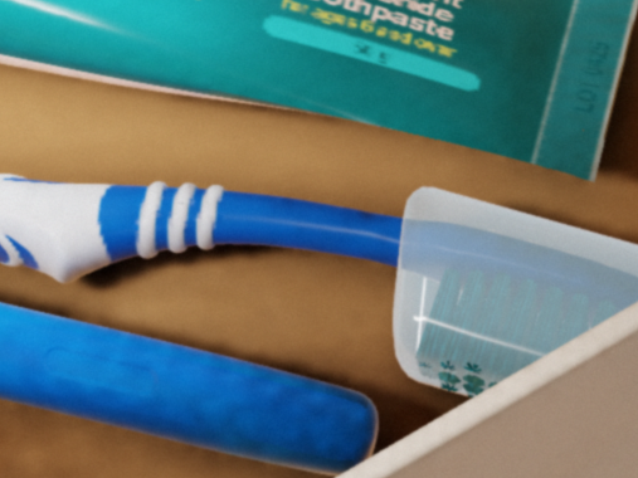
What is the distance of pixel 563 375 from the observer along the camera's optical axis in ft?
1.349

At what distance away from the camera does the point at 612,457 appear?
439mm

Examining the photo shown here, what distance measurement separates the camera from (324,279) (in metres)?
0.524

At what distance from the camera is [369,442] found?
0.506 meters

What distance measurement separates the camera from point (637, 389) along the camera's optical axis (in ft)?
1.399

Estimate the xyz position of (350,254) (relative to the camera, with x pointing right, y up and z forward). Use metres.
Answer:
(0.004, -0.002, 0.517)

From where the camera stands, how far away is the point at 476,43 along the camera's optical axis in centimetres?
52.1

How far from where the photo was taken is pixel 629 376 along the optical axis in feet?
1.384

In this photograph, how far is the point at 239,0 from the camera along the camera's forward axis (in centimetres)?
51.9

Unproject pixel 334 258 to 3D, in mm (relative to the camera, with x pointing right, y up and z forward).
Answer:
(2, -2, 525)

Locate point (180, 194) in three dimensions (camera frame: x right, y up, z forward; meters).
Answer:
(-0.016, 0.005, 0.517)

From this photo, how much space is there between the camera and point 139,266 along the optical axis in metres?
0.526

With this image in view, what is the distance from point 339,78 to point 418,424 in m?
0.042
